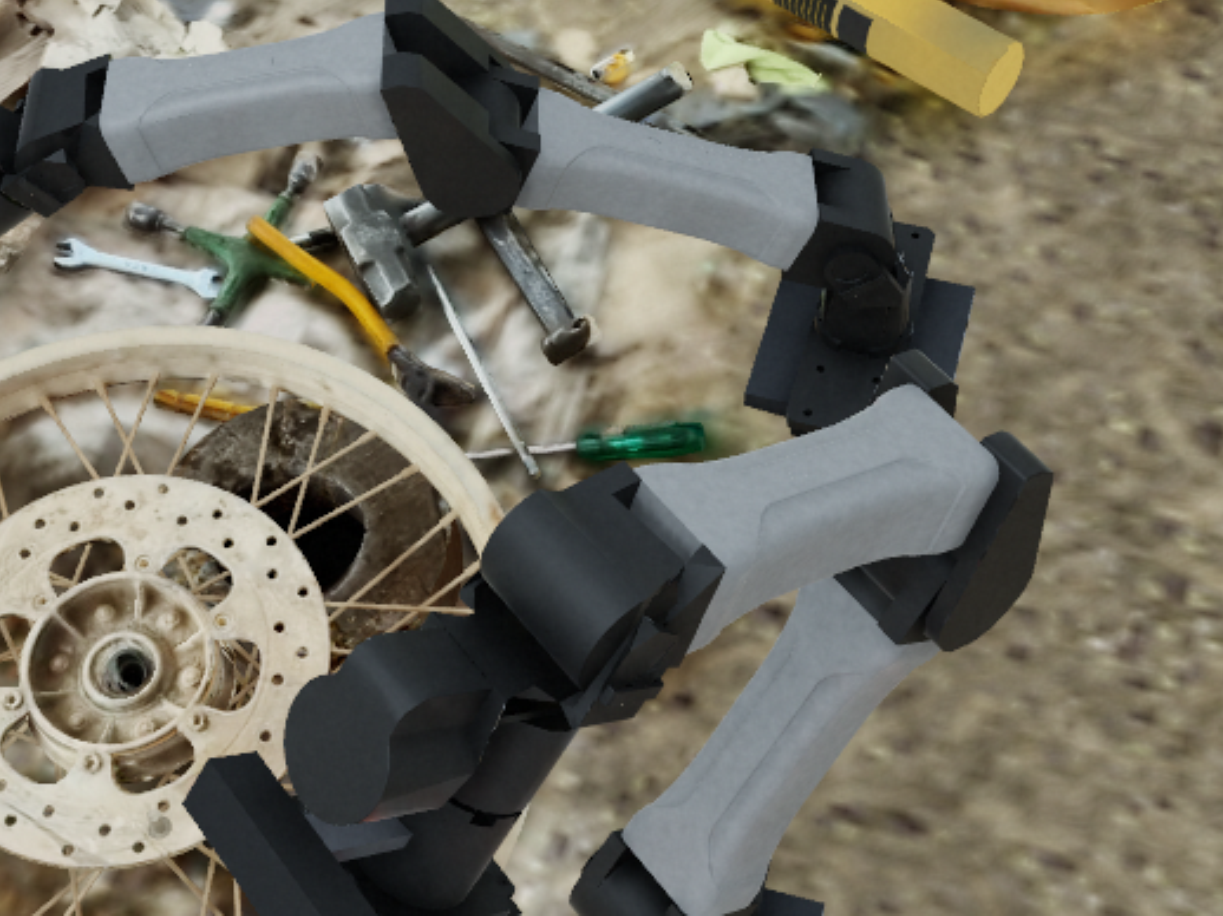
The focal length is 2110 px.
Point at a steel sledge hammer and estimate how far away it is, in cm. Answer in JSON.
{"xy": [381, 267], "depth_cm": 152.5}
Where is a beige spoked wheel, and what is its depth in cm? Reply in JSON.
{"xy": [114, 733], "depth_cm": 123.1}
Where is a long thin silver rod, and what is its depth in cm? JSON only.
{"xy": [487, 385], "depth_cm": 149.7}
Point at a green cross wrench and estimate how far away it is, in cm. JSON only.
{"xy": [152, 220], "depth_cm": 157.4}
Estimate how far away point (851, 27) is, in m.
1.695
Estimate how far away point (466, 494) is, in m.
1.318
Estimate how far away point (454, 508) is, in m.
1.333
